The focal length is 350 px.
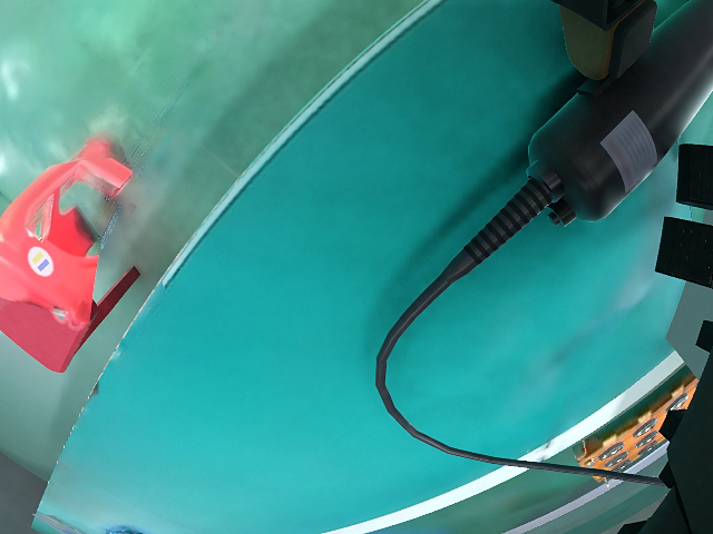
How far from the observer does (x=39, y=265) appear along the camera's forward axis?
1.413 ft

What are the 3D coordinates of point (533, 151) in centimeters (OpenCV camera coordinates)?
(5.5, -3.6, 9.7)

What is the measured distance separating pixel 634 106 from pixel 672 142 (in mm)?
22

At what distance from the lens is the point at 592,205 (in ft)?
0.282

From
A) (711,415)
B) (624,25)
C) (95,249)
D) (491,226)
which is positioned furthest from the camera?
(95,249)

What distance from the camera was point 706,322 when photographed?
4.3 centimetres

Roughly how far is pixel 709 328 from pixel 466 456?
138 millimetres

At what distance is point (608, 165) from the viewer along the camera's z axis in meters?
0.079

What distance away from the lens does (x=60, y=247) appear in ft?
1.567

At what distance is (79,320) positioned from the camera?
1.466 ft

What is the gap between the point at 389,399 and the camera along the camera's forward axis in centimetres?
14.7

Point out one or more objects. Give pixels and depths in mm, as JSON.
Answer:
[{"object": "red stool", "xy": [41, 322], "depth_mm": 463}, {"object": "black screwdriver cable", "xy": [519, 211], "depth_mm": 97}]

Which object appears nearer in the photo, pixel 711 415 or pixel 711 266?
pixel 711 415

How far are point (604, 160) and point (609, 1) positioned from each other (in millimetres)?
44

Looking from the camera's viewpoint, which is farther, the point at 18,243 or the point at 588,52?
the point at 18,243

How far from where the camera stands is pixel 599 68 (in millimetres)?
73

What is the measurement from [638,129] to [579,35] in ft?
0.104

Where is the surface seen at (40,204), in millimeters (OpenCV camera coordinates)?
(-615, -123, 486)
